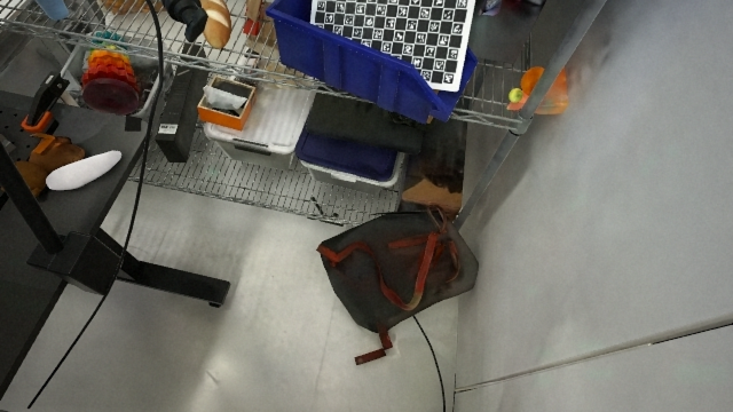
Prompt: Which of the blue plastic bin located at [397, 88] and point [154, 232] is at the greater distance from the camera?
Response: point [154, 232]

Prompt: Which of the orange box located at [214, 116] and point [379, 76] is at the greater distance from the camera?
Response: the orange box located at [214, 116]

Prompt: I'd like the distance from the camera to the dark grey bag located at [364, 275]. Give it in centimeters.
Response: 123 centimeters

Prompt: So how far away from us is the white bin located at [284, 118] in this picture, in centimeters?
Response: 129 centimeters

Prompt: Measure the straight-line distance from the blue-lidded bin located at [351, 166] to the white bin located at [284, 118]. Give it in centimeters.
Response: 28 centimeters

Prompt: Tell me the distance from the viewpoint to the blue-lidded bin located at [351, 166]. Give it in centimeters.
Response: 121 centimeters

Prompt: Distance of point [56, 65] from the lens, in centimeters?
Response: 141 centimeters

